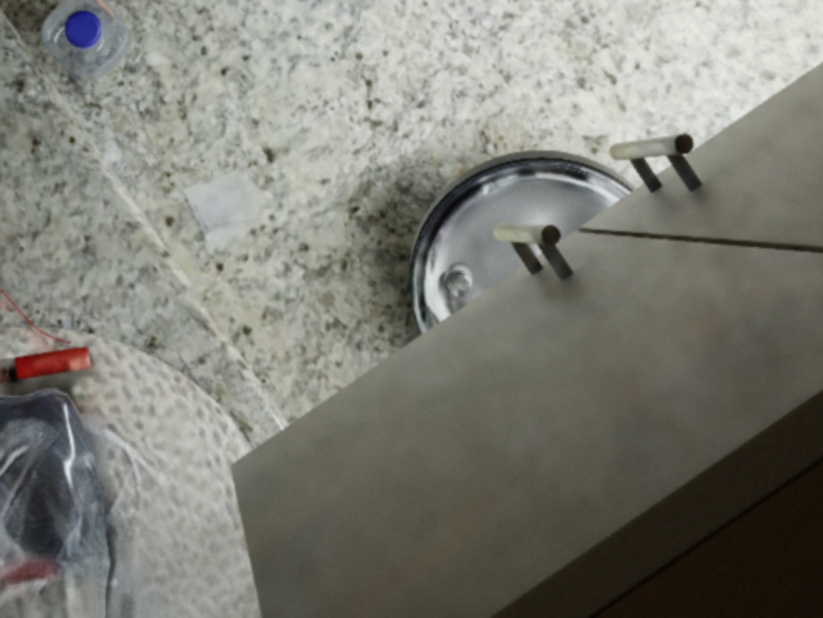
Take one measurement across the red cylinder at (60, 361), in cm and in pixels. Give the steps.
True size ≈ 6.3 cm
Endpoints: (15, 368), (90, 357)
Size in pixels = √((90 - 15)² + (368 - 357)²) = 76 px
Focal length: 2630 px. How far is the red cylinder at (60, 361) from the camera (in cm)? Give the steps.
Distance = focal length · true size / size in pixels = 2630 · 6.3 / 76 = 218.0 cm
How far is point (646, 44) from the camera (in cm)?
234.6
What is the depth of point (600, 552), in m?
0.84
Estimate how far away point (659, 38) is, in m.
2.35
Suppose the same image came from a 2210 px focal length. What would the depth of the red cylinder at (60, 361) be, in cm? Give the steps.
Distance = focal length · true size / size in pixels = 2210 · 6.3 / 76 = 183.2 cm
